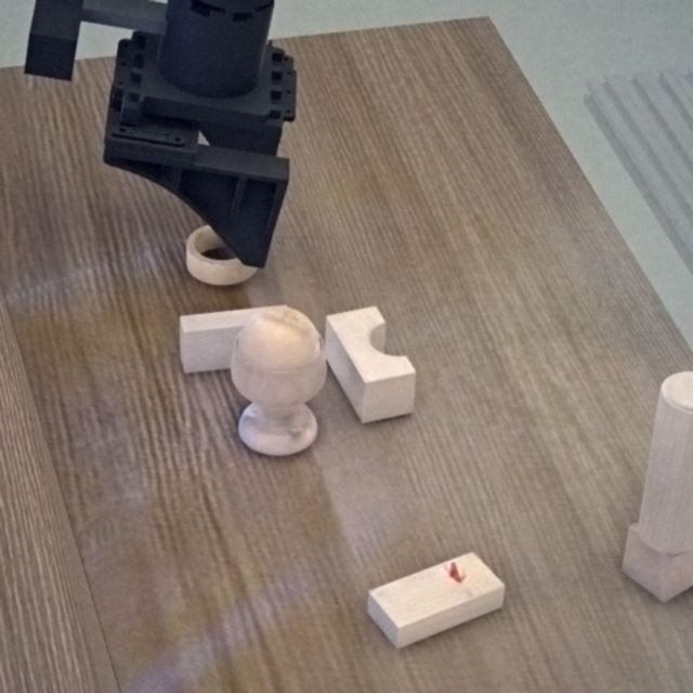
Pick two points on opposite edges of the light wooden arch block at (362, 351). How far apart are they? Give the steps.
Real size ≈ 6.8 cm
Endpoints: (341, 313), (399, 415)
Size in the image = √((399 - 341)² + (415 - 313)²) = 117 px
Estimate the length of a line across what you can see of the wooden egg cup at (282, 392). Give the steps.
Real size ≈ 4.0 cm
Endpoints: (240, 392), (317, 393)
Size in the image = √((317 - 240)² + (393 - 392)²) = 77 px
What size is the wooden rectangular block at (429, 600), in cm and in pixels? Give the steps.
Real size ≈ 6.3 cm
Endpoints: (376, 622), (495, 574)
Size in the image = √((495 - 376)² + (622 - 574)²) = 128 px
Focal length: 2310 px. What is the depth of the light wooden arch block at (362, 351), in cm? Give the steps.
Depth = focal length × real size / size in the image = 2310 × 6.8 / 117 = 134.3 cm
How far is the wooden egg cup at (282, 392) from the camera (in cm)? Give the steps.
Depth = focal length × real size / size in the image = 2310 × 4.0 / 77 = 120.0 cm
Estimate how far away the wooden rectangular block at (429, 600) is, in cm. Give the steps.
Depth = focal length × real size / size in the image = 2310 × 6.3 / 128 = 113.7 cm
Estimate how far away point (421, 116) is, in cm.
148.7
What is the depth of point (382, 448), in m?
1.23
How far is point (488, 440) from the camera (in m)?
1.24
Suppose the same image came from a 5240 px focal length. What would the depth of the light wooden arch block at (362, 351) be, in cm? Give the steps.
Depth = focal length × real size / size in the image = 5240 × 6.8 / 117 = 304.5 cm
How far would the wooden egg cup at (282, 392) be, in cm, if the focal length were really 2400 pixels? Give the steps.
Depth = focal length × real size / size in the image = 2400 × 4.0 / 77 = 124.7 cm
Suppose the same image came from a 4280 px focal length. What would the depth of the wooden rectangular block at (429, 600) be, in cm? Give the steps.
Depth = focal length × real size / size in the image = 4280 × 6.3 / 128 = 210.7 cm
